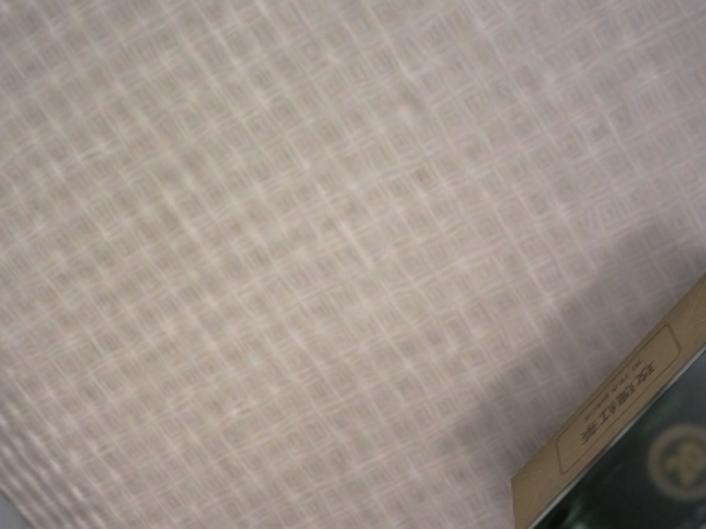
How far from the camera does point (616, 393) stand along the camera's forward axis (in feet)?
0.971

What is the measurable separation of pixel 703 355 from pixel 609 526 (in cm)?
5.5

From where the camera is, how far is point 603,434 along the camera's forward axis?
11.25 inches

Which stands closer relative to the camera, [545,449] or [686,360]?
[686,360]

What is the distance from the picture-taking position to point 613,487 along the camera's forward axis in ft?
0.927

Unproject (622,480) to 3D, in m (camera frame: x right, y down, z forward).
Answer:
(0.072, 0.058, 0.282)

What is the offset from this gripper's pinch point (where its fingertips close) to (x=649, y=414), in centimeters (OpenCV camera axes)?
(8.5, 3.1, 16.8)

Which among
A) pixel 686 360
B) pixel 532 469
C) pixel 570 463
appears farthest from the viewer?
pixel 532 469

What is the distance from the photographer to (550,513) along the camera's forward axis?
0.286 m

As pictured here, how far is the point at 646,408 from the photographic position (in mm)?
275

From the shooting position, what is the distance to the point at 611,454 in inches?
11.01

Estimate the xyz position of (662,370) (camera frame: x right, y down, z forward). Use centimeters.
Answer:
(8.3, 2.8, 28.0)

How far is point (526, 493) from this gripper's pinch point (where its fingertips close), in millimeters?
214

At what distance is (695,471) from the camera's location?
11.00 inches

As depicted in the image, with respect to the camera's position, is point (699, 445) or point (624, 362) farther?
point (624, 362)

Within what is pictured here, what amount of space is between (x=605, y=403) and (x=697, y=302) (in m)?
0.038

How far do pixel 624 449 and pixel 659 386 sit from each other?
0.75 inches

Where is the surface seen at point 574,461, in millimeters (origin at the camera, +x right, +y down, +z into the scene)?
(61, 55, 291)

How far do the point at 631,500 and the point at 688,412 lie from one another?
2.9cm

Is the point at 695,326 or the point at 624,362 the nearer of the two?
the point at 695,326

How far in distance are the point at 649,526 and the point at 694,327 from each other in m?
0.055

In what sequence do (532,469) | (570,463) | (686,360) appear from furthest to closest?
1. (532,469)
2. (570,463)
3. (686,360)

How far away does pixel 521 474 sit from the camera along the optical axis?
0.318m

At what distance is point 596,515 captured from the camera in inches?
11.24

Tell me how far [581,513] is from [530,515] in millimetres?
15
